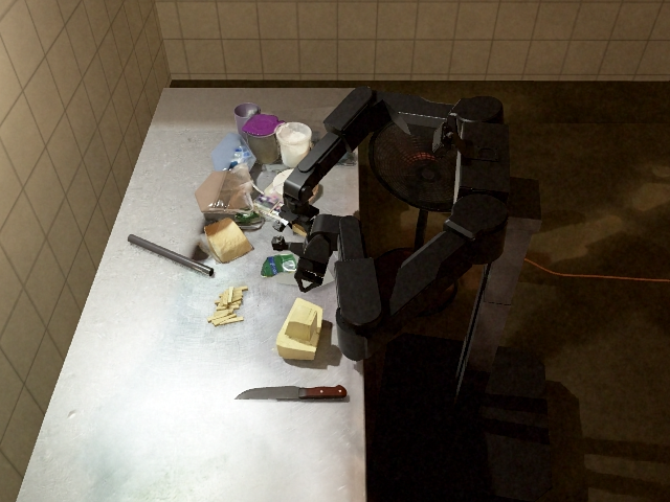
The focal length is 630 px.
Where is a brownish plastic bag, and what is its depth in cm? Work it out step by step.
Location: (222, 197)
Opposite edges: (196, 202), (255, 185)
Span in the image = √((255 − 196)² + (202 − 185)²) = 61 px
True span ≈ 19.1 cm
Distance = focal length × true span / span in the image = 630 × 19.1 / 61 = 197.3 cm
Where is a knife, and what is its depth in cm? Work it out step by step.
Location: (340, 393)
Opposite edges: (239, 393), (346, 392)
Span in the image = √((346 − 239)² + (393 − 392)²) = 107 px
True span ≈ 26.1 cm
Distance = focal length × true span / span in the image = 630 × 26.1 / 107 = 153.7 cm
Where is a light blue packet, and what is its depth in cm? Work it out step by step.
Location: (224, 155)
Opposite edges: (211, 152), (252, 152)
Span in the image = 252 − 211 = 41 px
True span ≈ 14.1 cm
Distance = focal length × true span / span in the image = 630 × 14.1 / 41 = 216.7 cm
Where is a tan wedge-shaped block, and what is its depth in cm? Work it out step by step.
Location: (229, 235)
Opposite edges: (218, 221), (235, 258)
Span in the image = √((235 − 218)² + (258 − 221)²) = 41 px
True span ≈ 12.6 cm
Distance = focal length × true span / span in the image = 630 × 12.6 / 41 = 193.6 cm
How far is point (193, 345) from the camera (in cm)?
165.0
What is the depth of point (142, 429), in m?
1.486
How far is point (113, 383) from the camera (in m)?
1.571
